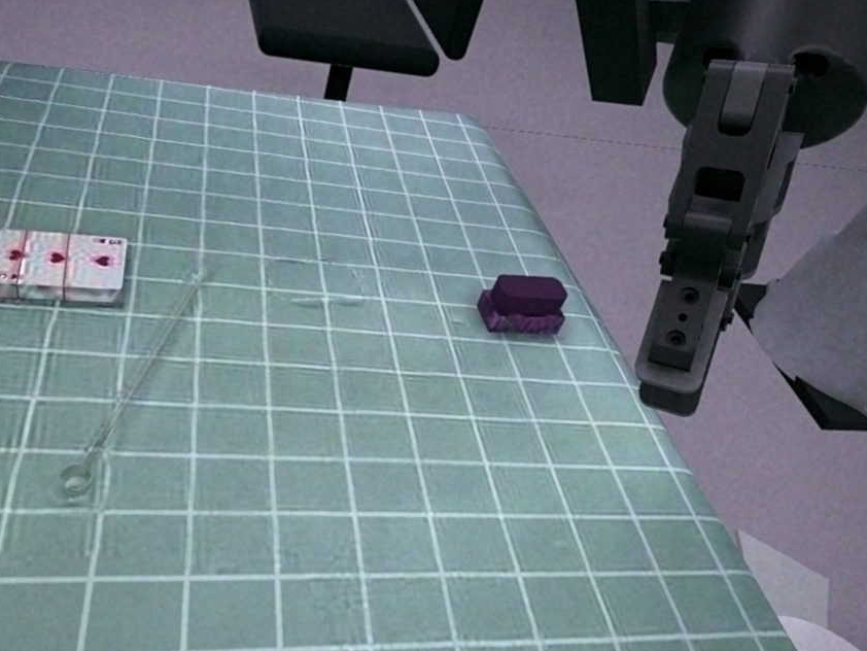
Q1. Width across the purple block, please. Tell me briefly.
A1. roughly 4.7 cm

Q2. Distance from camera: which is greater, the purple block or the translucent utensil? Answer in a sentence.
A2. The purple block is further away.

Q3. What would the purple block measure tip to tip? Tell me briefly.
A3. Maybe 6.6 cm.

